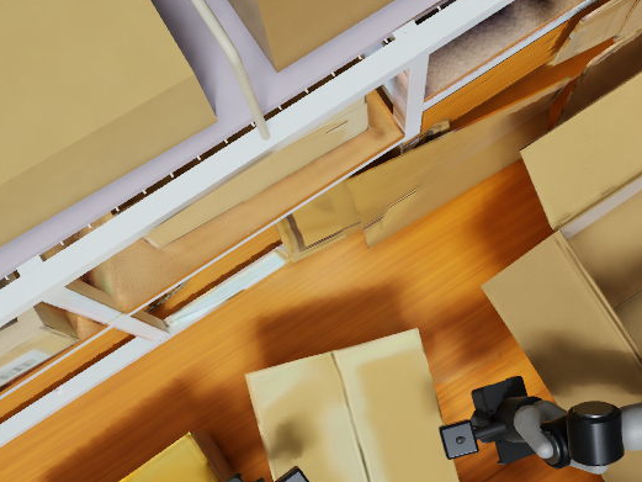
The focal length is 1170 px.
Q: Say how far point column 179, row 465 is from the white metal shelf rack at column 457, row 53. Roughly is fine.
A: 0.7 m
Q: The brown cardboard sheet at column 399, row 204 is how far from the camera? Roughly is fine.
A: 1.7 m
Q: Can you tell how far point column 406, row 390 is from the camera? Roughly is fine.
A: 1.6 m
